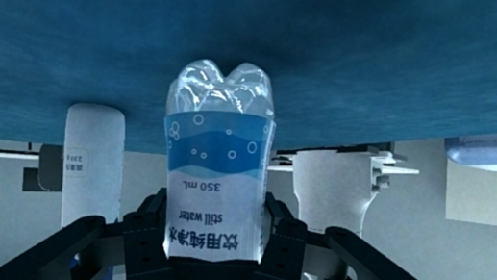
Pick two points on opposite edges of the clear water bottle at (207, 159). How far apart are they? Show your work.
Actual size ~ 5.2 cm
Endpoints: (167, 157), (268, 164)
Apparent size = sqrt((268 - 167)**2 + (164 - 157)**2) = 101 px
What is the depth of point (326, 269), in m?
0.106
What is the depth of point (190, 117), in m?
0.119
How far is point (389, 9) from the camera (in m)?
0.083
